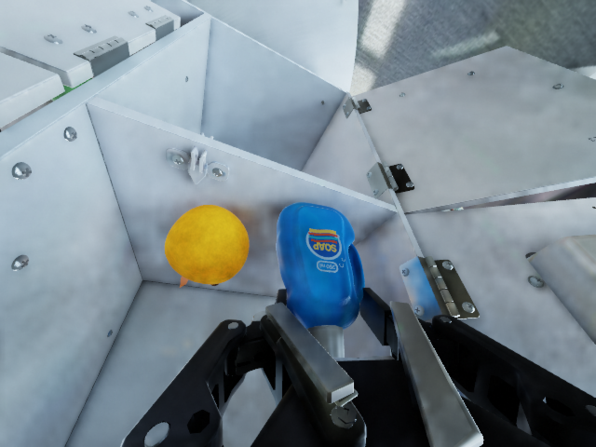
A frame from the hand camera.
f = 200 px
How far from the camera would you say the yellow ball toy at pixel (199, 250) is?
5.8 inches
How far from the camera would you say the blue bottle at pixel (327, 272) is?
5.4 inches
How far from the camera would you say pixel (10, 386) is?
4.6 inches
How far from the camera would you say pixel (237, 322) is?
3.9 inches
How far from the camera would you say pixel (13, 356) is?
4.4 inches
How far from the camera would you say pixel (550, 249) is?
5.8 inches
